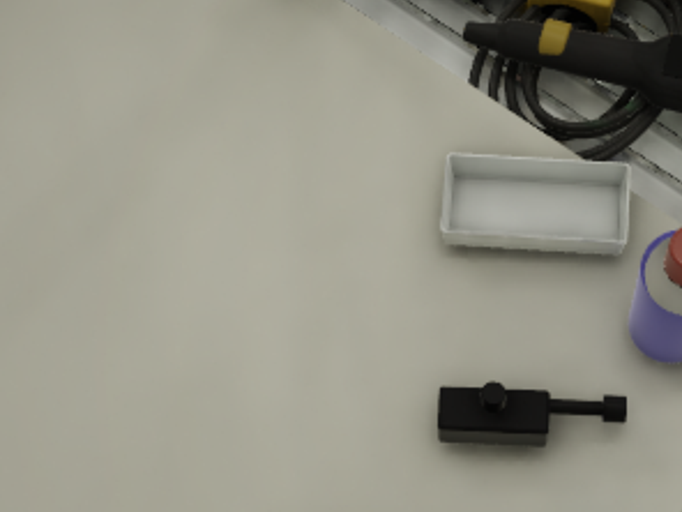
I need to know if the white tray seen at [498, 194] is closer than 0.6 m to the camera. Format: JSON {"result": false}
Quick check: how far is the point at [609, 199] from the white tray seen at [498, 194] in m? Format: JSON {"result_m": 0.08}
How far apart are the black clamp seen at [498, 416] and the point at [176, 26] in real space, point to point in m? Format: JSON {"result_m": 0.39}
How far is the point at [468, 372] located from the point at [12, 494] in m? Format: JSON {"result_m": 0.32}
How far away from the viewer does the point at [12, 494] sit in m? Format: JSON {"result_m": 1.27}
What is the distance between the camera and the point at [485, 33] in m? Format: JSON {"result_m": 1.43}
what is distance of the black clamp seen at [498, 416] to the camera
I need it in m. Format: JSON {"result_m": 1.24}
